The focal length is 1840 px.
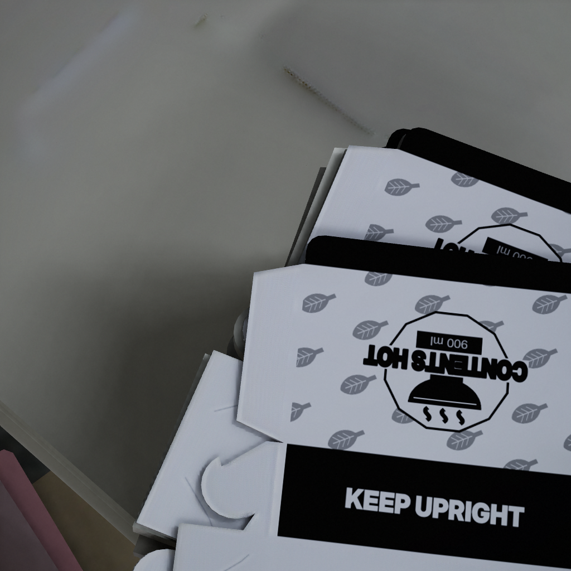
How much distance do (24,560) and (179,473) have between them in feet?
2.731

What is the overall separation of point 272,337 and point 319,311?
3.0cm

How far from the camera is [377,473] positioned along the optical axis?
0.978 meters

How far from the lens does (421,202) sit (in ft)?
3.427

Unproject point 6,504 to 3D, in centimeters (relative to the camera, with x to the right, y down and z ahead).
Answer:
(-27.0, 21.2, 178.6)

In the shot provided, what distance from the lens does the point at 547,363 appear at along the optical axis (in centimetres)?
100.5

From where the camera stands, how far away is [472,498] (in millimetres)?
975

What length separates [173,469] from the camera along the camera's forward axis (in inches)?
38.36

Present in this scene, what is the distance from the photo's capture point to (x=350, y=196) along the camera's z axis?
1.044 metres

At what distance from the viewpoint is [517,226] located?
41.01 inches

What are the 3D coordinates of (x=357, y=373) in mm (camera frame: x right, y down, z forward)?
(39, 48, 999)

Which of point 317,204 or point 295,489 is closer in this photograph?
point 295,489

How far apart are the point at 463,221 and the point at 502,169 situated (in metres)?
0.040

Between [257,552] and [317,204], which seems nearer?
[257,552]

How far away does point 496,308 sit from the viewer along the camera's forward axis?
3.335ft

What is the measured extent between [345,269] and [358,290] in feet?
0.047

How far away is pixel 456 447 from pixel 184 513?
5.89 inches

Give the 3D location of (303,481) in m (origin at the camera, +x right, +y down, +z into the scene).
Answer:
(0.010, 0.103, 0.973)

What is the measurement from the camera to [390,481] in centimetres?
97.6

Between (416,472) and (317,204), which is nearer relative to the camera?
(416,472)

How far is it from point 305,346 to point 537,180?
16.9 cm
